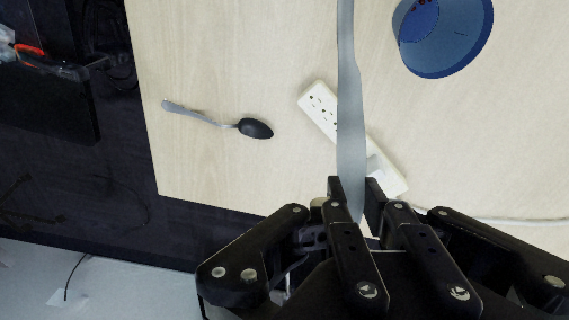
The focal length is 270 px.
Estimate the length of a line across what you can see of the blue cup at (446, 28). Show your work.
True span ≈ 12.0 cm
Edge pixels: (397, 44), (493, 14)
Apparent span = √((493 − 397)² + (44 − 14)²) = 101 px
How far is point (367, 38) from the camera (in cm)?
37.3
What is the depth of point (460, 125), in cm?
43.8
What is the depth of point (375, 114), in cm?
44.0
